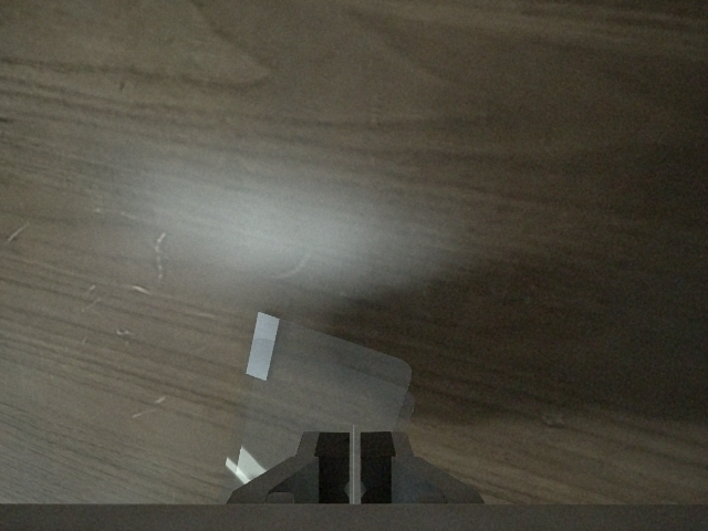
The camera's distance to the spot at pixel column 180, row 445 is greater than its distance to the spot at pixel column 646, row 16 by 71 millimetres.
From the lens, the spot at pixel column 490, row 399 is about 125 millimetres away.
Of the spot at pixel column 587, row 231 and the spot at pixel column 230, row 387, the one nearer the lens is the spot at pixel column 587, row 231.
The distance separating the spot at pixel column 139, row 245 and the spot at pixel column 180, row 445 is roughly 96 millimetres.
From the viewpoint of this photo, the spot at pixel column 139, row 245 is 140 millimetres away.
The estimated depth of the spot at pixel column 49, row 128 from the camera is 136 millimetres.
The distance of the spot at pixel column 230, row 387 from the spot at pixel column 490, row 399 is about 106 millimetres.
